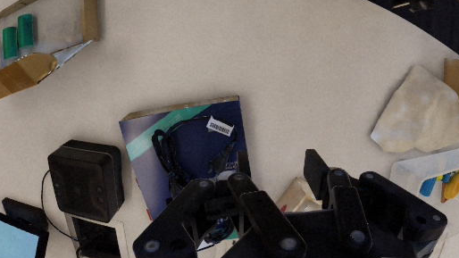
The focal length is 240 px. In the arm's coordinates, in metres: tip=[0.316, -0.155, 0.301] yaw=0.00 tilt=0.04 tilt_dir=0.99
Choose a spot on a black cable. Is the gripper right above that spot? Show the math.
Black cable: at (217, 123)
Where the gripper would land: (250, 107)
Offset right in the image ≈ -0.049 m
Offset up in the image ≈ -0.005 m
Image right, in the arm's axes = (cos(yaw), sin(yaw)) = (cos(0.00), sin(0.00)) = (1.000, 0.000)
Image up, in the arm's axes = (-sin(yaw), cos(yaw)) = (0.000, 1.000)
Move = offset right * image right + offset up * image up = -0.049 * (1.000, 0.000) + (-0.005) * (0.000, 1.000) = (-0.049, -0.005) m
Goal = tip + move = (0.316, -0.155) + (-0.049, -0.005) = (0.267, -0.160) m
Length of the move = sqrt((-0.049)^2 + (-0.005)^2) = 0.049 m
Lined up (within 0.02 m)? 0.049 >= 0.02, so no
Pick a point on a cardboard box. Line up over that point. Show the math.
Cardboard box: at (72, 3)
Where the gripper would land: (250, 107)
Offset right in the image ≈ -0.295 m
Offset up in the image ≈ 0.198 m
Image right, in the arm's axes = (cos(yaw), sin(yaw)) = (cos(0.00), sin(0.00)) = (1.000, 0.000)
Image up, in the arm's axes = (-sin(yaw), cos(yaw)) = (0.000, 1.000)
Move = offset right * image right + offset up * image up = -0.295 * (1.000, 0.000) + 0.198 * (0.000, 1.000) = (-0.295, 0.198) m
Goal = tip + move = (0.316, -0.155) + (-0.295, 0.198) = (0.021, 0.043) m
Length of the move = sqrt((-0.295)^2 + 0.198^2) = 0.355 m
Lined up already (within 0.02 m)? 0.355 >= 0.02, so no
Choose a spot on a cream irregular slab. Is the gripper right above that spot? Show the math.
Cream irregular slab: at (438, 107)
Where the gripper would land: (250, 107)
Offset right in the image ≈ 0.348 m
Offset up in the image ≈ 0.018 m
Image right, in the arm's axes = (cos(yaw), sin(yaw)) = (cos(0.00), sin(0.00)) = (1.000, 0.000)
Image up, in the arm's axes = (-sin(yaw), cos(yaw)) = (0.000, 1.000)
Move = offset right * image right + offset up * image up = 0.348 * (1.000, 0.000) + 0.018 * (0.000, 1.000) = (0.348, 0.018) m
Goal = tip + move = (0.316, -0.155) + (0.348, 0.018) = (0.664, -0.137) m
Length of the move = sqrt(0.348^2 + 0.018^2) = 0.348 m
Lined up (within 0.02 m)? 0.348 >= 0.02, so no
